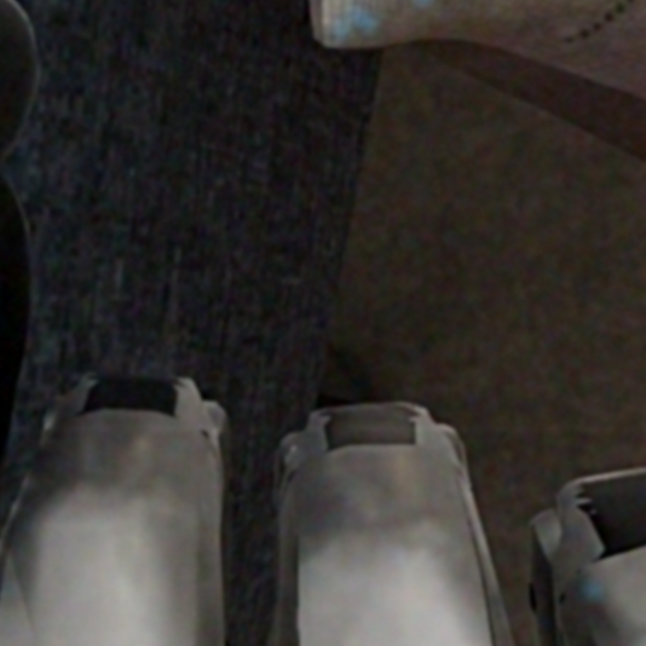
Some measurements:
(1) Is point x=358, y=604 at less than 10 cm from the camera? Write 1 for yes and 0 for no.
Solution: 1
(2) What's the distance to point x=237, y=321 from the camera position?
Solution: Approximately 27.1 cm.
(3) Farther one, point x=476, y=444 or point x=91, y=534?
Solution: The more distant is point x=476, y=444.
(4) Please estimate how far point x=237, y=321 lies from point x=181, y=609.
Solution: Close to 20.4 cm.
(5) Is it point x=326, y=645 or point x=520, y=123 that's closer to the camera?
Solution: Point x=326, y=645 is nearer.
(6) Work out how far point x=181, y=609 is from the camera's viewpoint.
Solution: I'd estimate 6.7 cm.
